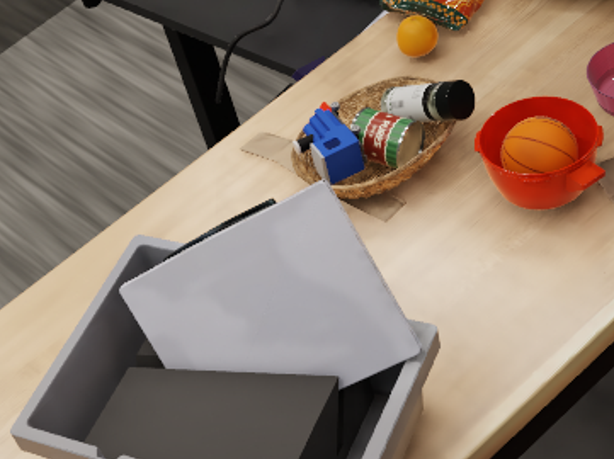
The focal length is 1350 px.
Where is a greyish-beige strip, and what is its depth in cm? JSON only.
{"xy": [278, 152], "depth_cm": 178.8}
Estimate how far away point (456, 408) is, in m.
1.439
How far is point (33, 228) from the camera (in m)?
3.335
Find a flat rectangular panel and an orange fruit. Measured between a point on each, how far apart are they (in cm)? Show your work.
Flat rectangular panel: pixel (252, 315), depth ~ 138.5 cm
Orange fruit: pixel (422, 39), depth ~ 181.7 cm
Difference across the image ~ 41.9 cm
Depth difference = 181.7 - 138.5 = 43.2 cm
Distance = sqrt(difference across the image**2 + depth difference**2) = sqrt(41.9**2 + 43.2**2) = 60.2 cm
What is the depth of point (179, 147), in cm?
340.4
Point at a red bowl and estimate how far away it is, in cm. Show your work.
Location: (504, 119)
Edge pixels: (491, 179), (596, 121)
Apparent size = sqrt((596 - 491)**2 + (179 - 121)**2) = 120 px
True size ~ 13.9 cm
Depth = focal length * true size / apparent size = 1350 * 13.9 / 120 = 156.4 cm
